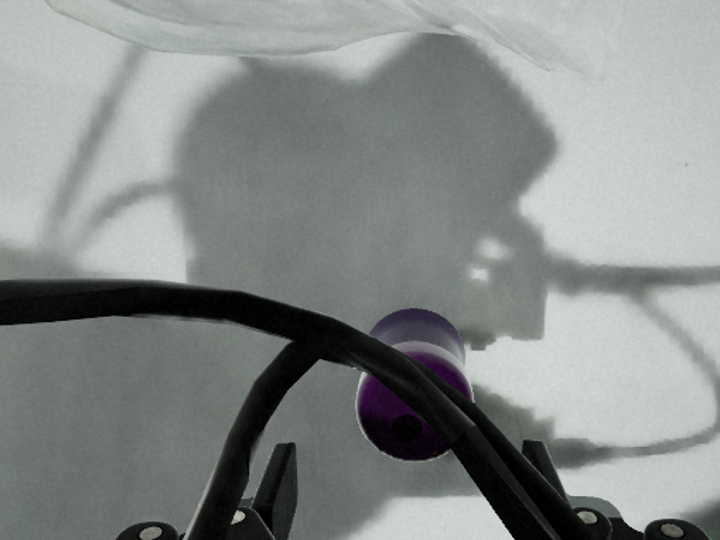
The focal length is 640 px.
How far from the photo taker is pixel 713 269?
27.0 centimetres

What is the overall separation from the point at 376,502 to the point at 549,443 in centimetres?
8.8

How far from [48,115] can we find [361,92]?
0.130 m

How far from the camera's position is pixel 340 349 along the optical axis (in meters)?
0.100

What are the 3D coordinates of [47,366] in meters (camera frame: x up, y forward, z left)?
(-0.045, 0.304, 0.143)

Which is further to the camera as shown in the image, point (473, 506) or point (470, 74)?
point (473, 506)

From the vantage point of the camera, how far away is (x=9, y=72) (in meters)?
0.272

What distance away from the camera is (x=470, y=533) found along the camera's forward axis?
310 mm

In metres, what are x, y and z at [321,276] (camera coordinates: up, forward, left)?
(-0.003, 0.284, 0.016)

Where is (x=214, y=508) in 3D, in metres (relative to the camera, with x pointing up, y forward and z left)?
(-0.030, 0.083, 0.019)

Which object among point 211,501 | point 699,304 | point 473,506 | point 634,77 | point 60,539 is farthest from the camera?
point 60,539

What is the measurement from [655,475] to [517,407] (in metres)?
0.076

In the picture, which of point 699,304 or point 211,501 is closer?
point 211,501

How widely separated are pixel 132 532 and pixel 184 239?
0.501 feet

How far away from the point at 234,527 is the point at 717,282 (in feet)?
0.748

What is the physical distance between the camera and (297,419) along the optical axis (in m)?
0.301

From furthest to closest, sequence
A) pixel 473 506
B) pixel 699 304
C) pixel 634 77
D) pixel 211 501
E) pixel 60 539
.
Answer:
1. pixel 60 539
2. pixel 473 506
3. pixel 699 304
4. pixel 634 77
5. pixel 211 501

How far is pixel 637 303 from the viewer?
0.276 meters

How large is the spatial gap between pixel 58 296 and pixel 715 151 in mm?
264

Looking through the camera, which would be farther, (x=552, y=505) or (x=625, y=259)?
(x=625, y=259)

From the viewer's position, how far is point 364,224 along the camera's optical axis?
277 millimetres

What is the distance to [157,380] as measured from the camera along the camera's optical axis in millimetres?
302

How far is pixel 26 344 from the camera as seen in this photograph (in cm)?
30.2
